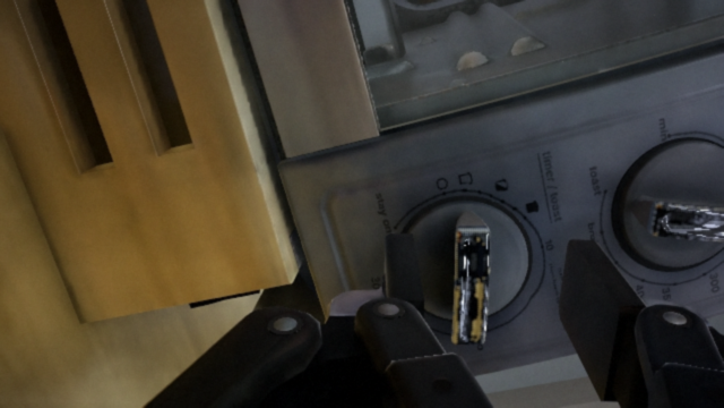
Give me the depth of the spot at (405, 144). about 180 mm
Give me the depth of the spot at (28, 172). about 186 mm
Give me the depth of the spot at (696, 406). about 91 mm
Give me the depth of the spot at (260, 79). about 185 mm
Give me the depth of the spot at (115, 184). about 184 mm
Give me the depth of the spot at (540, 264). about 190 mm
